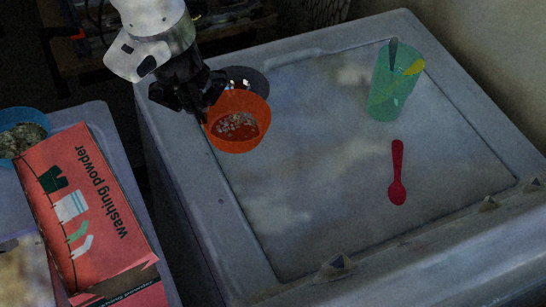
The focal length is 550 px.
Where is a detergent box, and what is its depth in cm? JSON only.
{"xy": [49, 175], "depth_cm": 69.1}
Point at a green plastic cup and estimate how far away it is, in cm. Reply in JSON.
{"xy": [386, 110], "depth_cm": 105.5}
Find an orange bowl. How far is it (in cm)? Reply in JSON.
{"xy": [262, 113], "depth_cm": 94.7}
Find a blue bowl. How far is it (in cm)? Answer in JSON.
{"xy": [22, 116], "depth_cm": 99.9}
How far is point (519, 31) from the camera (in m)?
1.110
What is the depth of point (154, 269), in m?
0.654
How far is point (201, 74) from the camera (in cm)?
81.3
